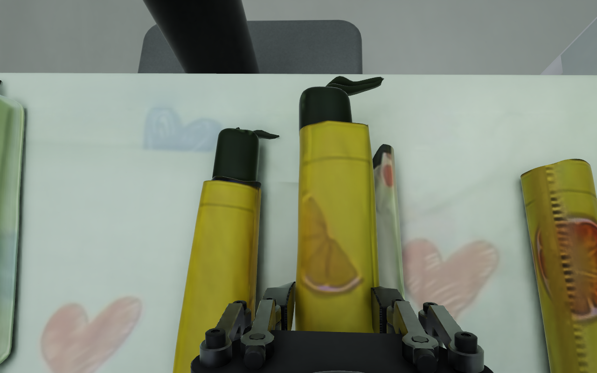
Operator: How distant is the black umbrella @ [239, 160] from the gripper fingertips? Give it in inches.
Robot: Around 5.3 in.
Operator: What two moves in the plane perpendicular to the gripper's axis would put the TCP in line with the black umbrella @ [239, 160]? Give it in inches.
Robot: Left by 2.9 in, up by 3.1 in.
